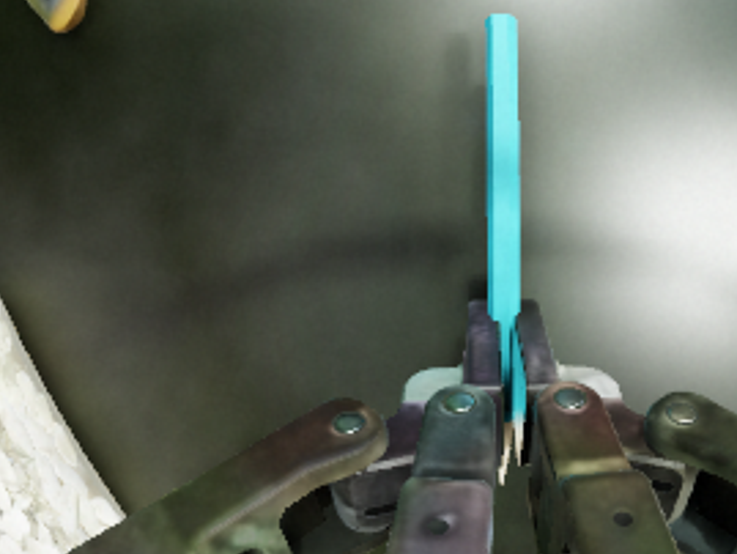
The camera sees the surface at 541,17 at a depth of one hundred twenty-seven millimetres.
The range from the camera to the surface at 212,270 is one hundred sixty millimetres.
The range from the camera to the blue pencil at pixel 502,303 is one hundred twelve millimetres.
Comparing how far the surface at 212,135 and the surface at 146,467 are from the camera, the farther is the surface at 146,467.
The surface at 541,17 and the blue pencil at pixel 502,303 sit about eighty-two millimetres from each other.
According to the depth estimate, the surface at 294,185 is one hundred fifty millimetres from the camera.
